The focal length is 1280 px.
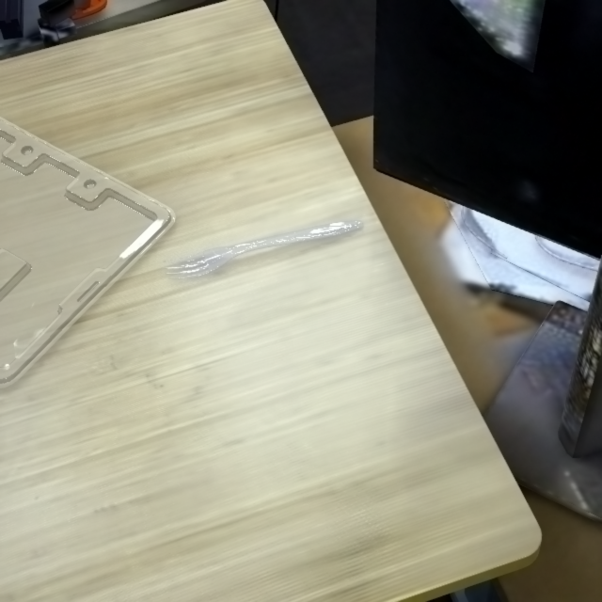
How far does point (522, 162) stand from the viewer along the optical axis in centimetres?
101.8

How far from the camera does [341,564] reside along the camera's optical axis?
3.061 ft

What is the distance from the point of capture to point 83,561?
3.104ft

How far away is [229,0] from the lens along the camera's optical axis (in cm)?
132.7

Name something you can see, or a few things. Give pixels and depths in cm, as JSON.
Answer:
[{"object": "plastic cutlery", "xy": [326, 231], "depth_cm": 112.0}]

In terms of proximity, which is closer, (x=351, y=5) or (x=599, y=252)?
(x=599, y=252)

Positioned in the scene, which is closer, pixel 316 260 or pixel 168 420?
pixel 168 420

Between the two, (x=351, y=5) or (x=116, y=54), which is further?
(x=351, y=5)

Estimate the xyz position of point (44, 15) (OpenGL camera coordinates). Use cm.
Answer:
(-28.2, 31.4, -140.4)

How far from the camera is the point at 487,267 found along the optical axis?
1.310 metres

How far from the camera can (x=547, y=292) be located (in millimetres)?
1287

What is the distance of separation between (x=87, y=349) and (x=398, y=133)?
32.1 cm

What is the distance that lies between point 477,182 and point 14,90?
485mm

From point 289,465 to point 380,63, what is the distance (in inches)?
13.24

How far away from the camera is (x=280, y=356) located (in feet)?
3.442

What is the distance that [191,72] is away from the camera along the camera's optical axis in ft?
4.143

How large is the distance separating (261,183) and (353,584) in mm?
403

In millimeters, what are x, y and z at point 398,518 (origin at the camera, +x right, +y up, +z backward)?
(73, -163, -953)
